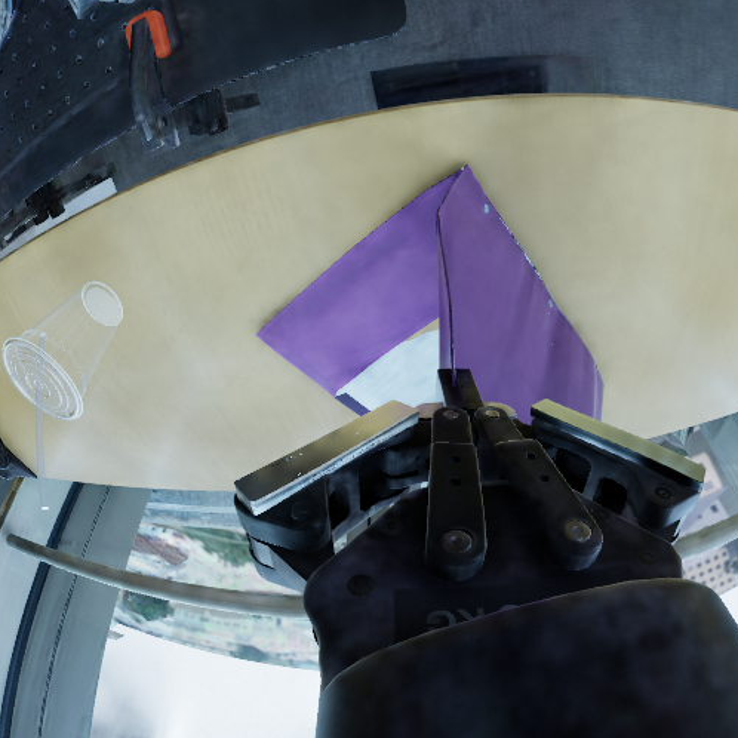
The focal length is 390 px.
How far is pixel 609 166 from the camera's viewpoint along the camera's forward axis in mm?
237

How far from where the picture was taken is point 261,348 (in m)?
0.384

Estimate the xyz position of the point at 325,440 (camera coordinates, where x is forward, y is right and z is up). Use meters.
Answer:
(0.103, -0.012, -0.019)

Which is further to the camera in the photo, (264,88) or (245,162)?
(264,88)

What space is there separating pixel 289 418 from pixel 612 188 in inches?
16.12

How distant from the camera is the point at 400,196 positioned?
27.3 cm

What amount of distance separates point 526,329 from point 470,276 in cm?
7.3

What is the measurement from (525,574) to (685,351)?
1.502 feet

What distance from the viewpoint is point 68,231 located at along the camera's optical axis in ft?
0.966

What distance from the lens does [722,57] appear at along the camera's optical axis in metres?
0.517

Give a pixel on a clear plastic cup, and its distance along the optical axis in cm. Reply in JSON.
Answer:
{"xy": [98, 307], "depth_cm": 31.6}

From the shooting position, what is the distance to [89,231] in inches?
11.63

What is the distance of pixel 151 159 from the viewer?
0.896 meters

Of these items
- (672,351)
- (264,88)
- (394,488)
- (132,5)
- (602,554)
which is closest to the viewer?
(602,554)

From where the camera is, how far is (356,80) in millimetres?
763

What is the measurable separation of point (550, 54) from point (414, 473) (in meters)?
1.050

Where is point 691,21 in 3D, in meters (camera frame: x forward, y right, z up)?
(0.481, 0.856, 0.931)

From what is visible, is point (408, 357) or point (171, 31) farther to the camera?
point (408, 357)
